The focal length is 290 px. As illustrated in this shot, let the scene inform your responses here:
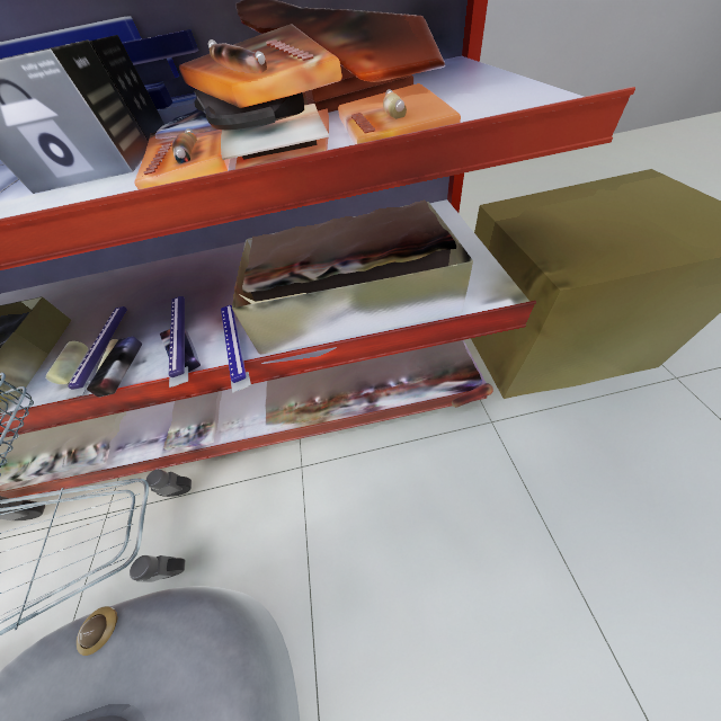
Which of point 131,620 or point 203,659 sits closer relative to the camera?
point 203,659

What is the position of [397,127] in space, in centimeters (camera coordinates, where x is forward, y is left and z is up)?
(36.6, -4.5, 28.9)

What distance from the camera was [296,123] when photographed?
39.7 centimetres

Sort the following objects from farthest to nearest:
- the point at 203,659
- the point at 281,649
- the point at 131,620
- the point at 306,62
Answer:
the point at 281,649
the point at 131,620
the point at 203,659
the point at 306,62

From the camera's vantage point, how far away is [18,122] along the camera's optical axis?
0.388 metres

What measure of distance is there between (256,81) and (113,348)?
0.599 m

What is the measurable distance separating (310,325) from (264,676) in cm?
60.2

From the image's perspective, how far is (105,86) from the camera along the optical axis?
16.89 inches

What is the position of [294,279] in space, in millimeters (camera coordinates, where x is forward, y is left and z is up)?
(546, 122, 149)

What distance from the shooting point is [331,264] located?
57.5 cm

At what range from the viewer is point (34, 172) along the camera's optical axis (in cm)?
43.1

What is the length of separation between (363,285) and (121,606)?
2.420 ft

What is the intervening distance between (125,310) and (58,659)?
2.319 feet

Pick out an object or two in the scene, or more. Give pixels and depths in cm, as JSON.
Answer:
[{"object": "open carton", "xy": [297, 316], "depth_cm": 56.6}, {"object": "orange pack", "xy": [305, 60], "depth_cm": 36.3}, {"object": "purple strip", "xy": [177, 335], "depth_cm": 64.0}]

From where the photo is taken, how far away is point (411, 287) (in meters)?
0.557

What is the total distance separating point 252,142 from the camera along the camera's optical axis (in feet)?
1.232

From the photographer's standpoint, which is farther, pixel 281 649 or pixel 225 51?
pixel 281 649

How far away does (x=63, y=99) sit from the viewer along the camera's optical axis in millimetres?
379
